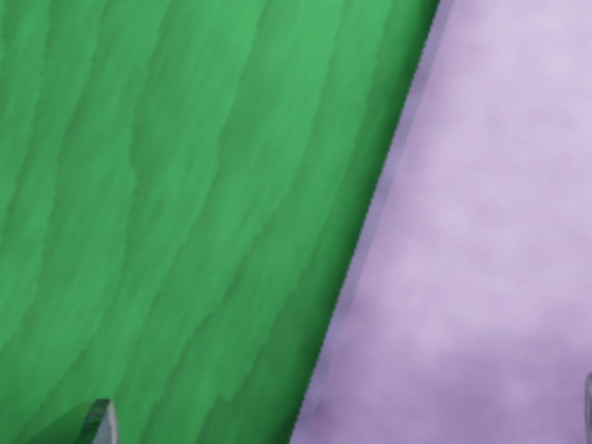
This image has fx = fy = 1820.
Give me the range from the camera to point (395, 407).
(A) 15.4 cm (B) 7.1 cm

(A) 15.4 cm

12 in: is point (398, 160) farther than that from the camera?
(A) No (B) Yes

(A) No

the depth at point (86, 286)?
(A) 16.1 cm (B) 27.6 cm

(A) 16.1 cm

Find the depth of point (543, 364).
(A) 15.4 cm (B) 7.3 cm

(A) 15.4 cm

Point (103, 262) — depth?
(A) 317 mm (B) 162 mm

(B) 162 mm

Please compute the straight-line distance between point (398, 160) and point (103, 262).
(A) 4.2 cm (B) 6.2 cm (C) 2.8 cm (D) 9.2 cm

(C) 2.8 cm

